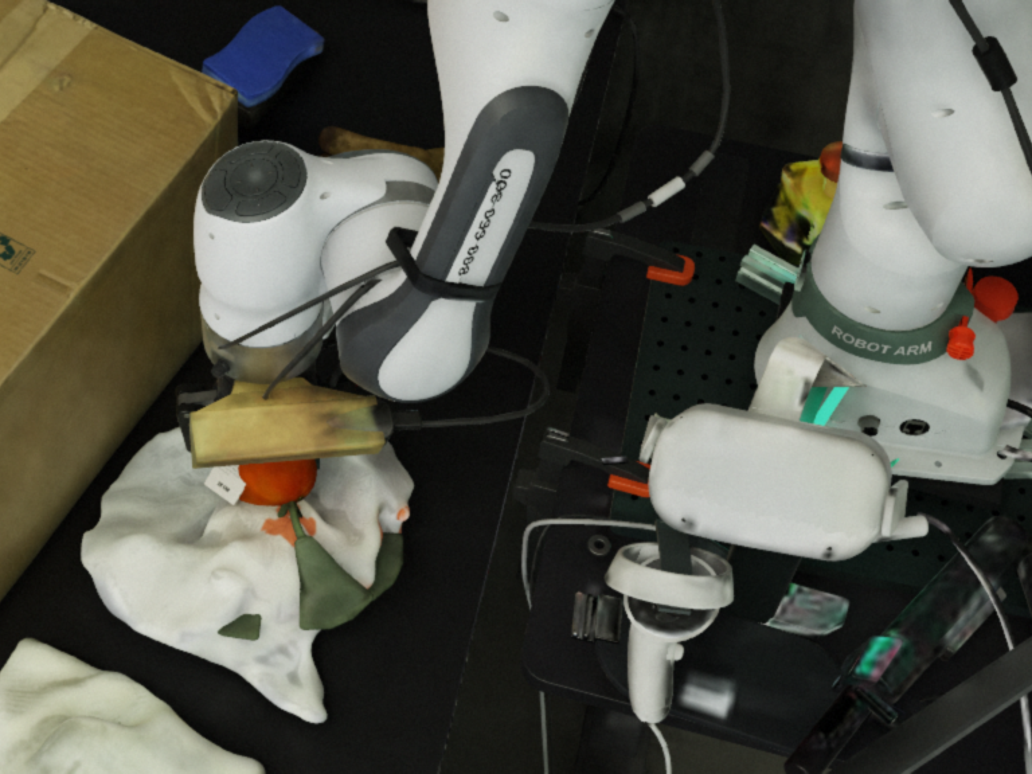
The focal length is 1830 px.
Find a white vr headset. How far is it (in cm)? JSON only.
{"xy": [750, 500], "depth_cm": 127.2}
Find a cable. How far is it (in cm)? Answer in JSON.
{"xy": [609, 169], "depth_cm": 212.2}
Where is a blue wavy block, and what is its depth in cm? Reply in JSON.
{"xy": [257, 61], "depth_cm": 177.2}
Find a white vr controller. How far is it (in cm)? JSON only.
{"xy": [652, 625], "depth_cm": 134.6}
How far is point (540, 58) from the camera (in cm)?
107.3
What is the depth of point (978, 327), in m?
1.460
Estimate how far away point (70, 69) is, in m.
1.460
